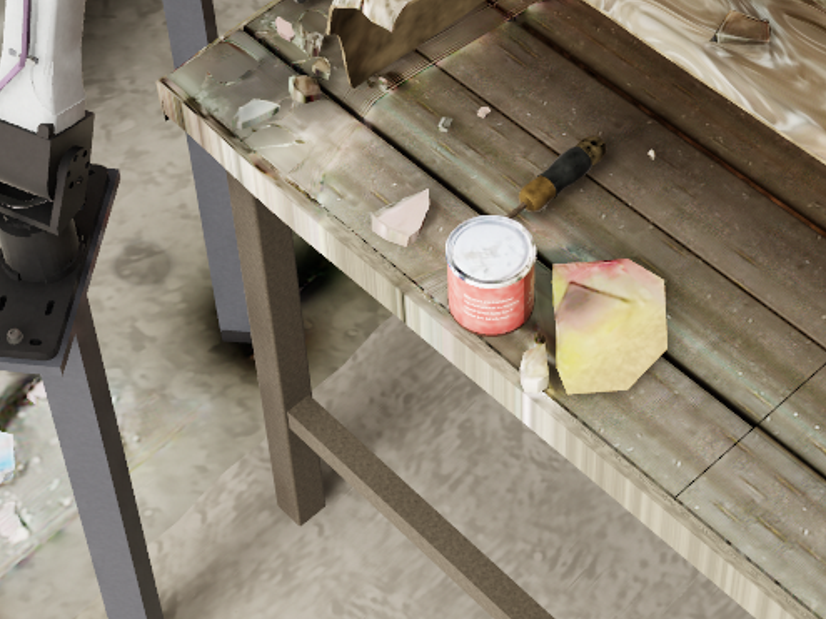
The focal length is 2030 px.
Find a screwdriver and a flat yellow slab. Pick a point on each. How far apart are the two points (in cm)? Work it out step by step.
Screwdriver: pixel (578, 166), depth ~ 171.1 cm
Flat yellow slab: pixel (598, 299), depth ~ 162.9 cm
Offset across the image ~ 10.2 cm
Depth offset = 171.1 - 162.9 = 8.2 cm
Distance = sqrt(offset across the image**2 + depth offset**2) = sqrt(10.2**2 + 8.2**2) = 13.1 cm
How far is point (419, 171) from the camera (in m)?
1.75
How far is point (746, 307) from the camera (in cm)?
162.1
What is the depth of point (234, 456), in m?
2.44
